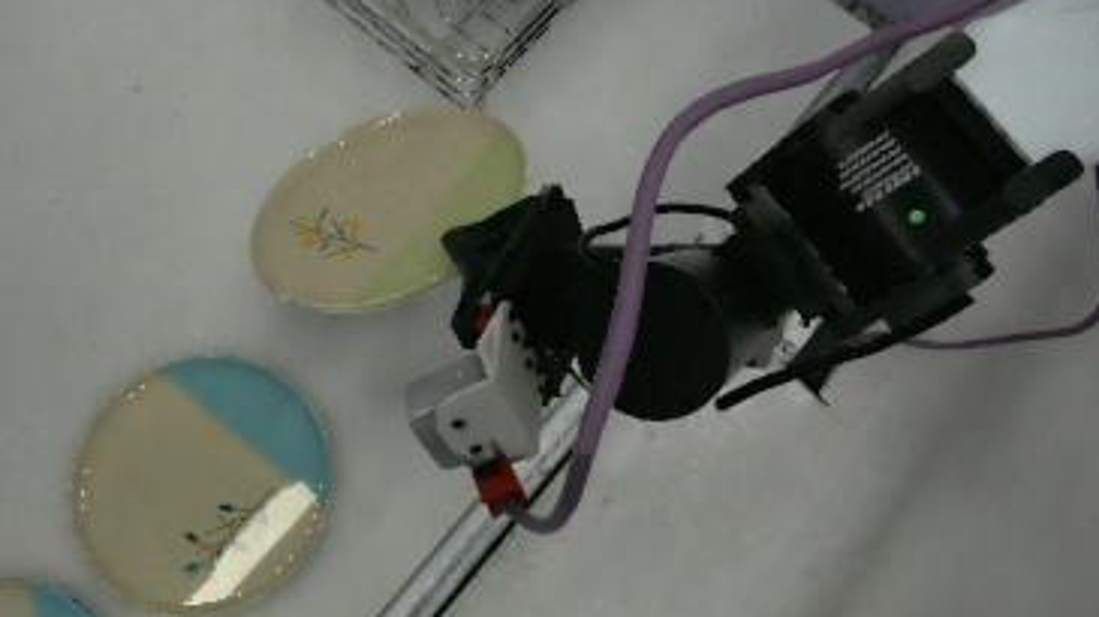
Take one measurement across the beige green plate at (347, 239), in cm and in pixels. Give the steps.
Actual size ~ 21.3 cm
Opposite edges: (256, 276), (523, 143)
Apparent size = sqrt((523 - 256)**2 + (276 - 143)**2) = 298 px
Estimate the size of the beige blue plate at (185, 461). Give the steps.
Actual size ~ 21.0 cm
Opposite edges: (200, 355), (200, 616)
Apparent size = 616 - 355 = 261 px
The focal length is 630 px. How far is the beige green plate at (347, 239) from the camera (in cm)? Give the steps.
Depth = focal length * actual size / apparent size = 630 * 21.3 / 298 = 45.0 cm
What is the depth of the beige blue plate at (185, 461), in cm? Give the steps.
Depth = focal length * actual size / apparent size = 630 * 21.0 / 261 = 50.7 cm
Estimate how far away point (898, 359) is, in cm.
56.3
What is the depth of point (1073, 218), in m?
0.60
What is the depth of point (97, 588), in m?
0.51
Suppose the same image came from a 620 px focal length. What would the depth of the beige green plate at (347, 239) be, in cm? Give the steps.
Depth = focal length * actual size / apparent size = 620 * 21.3 / 298 = 44.3 cm
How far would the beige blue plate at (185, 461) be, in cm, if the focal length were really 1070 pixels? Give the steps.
Depth = focal length * actual size / apparent size = 1070 * 21.0 / 261 = 86.1 cm
